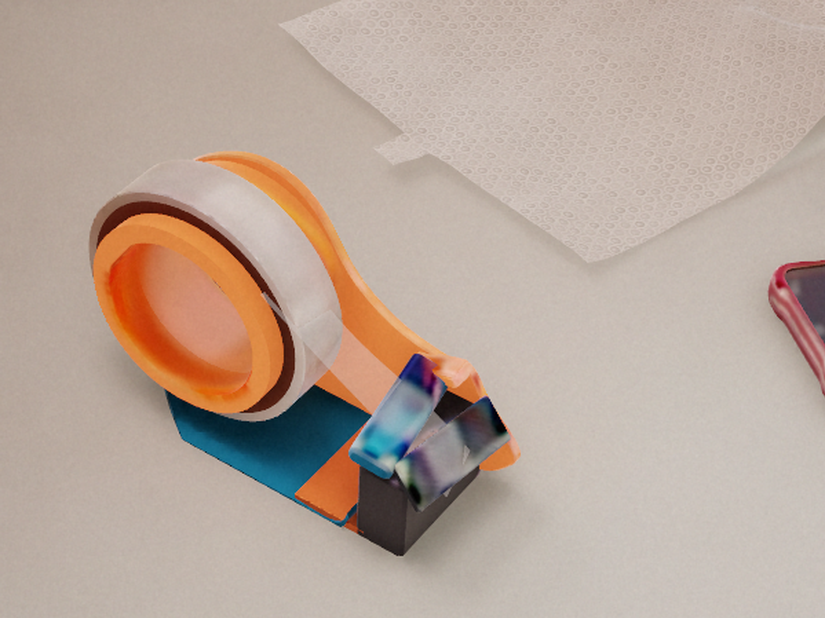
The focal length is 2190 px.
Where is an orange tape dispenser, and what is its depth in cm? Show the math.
Pixel: (347, 437)
Edge pixels: (127, 185), (436, 520)
Apparent span = √((436 − 127)² + (520 − 185)²) = 456 px
Actual span ≈ 15.5 cm
Depth = focal length × actual span / apparent span = 2190 × 15.5 / 456 = 74.4 cm
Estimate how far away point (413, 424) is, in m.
0.73
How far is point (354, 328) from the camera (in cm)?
77.3
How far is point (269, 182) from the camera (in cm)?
75.0
